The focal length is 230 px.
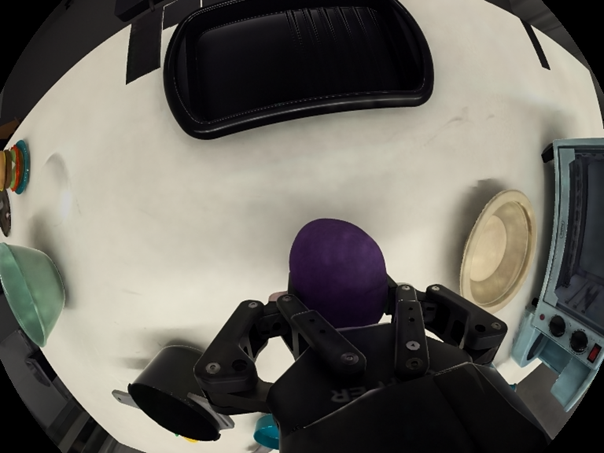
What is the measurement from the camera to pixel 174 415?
0.636ft

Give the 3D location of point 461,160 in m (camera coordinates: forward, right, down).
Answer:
(0.202, 0.177, -0.074)

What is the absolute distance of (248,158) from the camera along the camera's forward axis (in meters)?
0.195

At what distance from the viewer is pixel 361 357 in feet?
0.224

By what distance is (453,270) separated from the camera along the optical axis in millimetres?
228

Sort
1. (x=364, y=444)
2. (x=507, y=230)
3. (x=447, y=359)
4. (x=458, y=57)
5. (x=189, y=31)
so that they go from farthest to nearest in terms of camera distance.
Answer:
(x=507, y=230)
(x=458, y=57)
(x=189, y=31)
(x=447, y=359)
(x=364, y=444)

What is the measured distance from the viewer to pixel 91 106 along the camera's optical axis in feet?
0.552

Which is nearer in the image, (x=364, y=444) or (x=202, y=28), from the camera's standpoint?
(x=364, y=444)

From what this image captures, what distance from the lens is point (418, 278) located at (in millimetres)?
226

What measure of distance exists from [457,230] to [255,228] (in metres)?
0.220

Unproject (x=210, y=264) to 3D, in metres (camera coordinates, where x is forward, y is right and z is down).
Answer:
(0.213, -0.092, 0.038)

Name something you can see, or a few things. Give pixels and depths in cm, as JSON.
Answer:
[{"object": "black baking tray", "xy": [318, 69], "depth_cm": 17.9}, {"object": "mint green bowl", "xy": [53, 292], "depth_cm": 17.3}, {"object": "beige bowl", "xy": [505, 265], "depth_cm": 22.5}]

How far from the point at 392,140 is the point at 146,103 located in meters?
0.257

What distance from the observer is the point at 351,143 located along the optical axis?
196 millimetres

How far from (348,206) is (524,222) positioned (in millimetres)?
249

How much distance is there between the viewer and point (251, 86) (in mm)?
180

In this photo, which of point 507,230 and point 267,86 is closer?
point 267,86

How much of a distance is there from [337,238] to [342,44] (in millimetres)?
196
